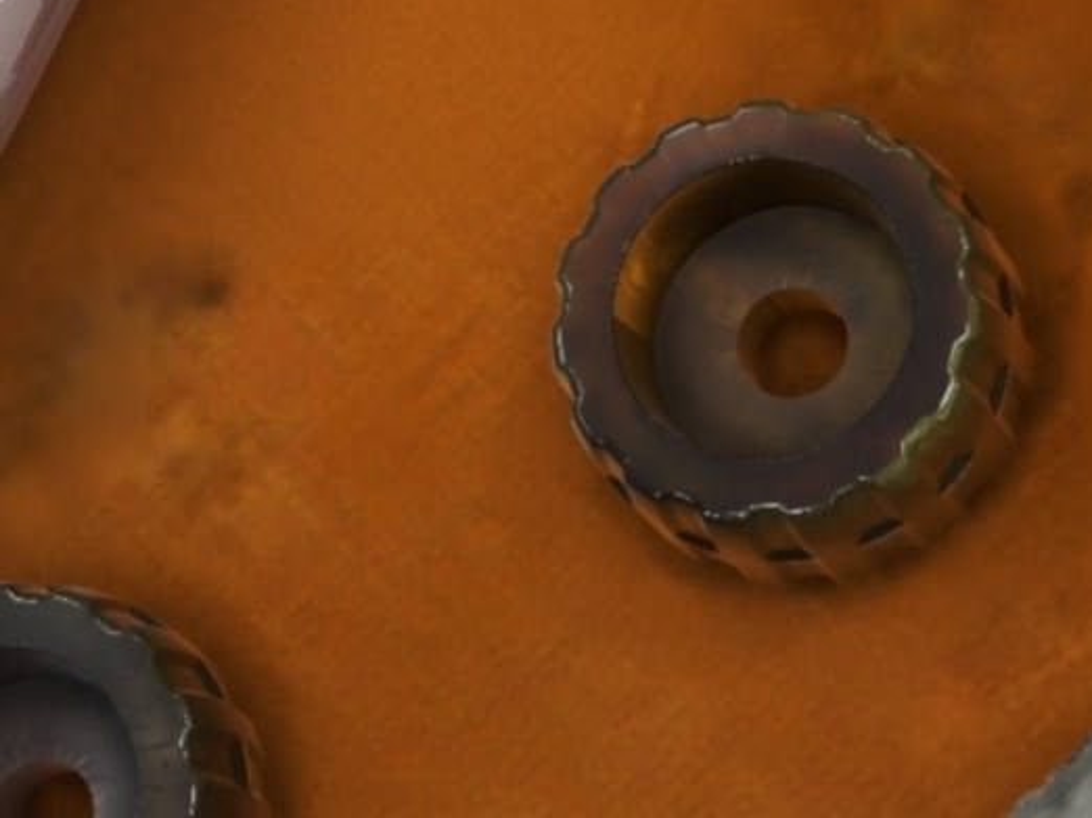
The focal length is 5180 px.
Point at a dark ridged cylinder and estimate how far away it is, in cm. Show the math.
Pixel: (678, 377)
Edge pixels: (617, 166), (961, 511)
Apparent size = sqrt((961 - 617)^2 + (511 - 166)^2) = 487 px
Physical size: about 6.5 cm
Depth = focal length * physical size / apparent size = 5180 * 6.5 / 487 = 69.1 cm
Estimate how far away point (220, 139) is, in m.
0.74
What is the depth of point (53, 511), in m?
0.73
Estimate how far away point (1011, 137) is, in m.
0.71
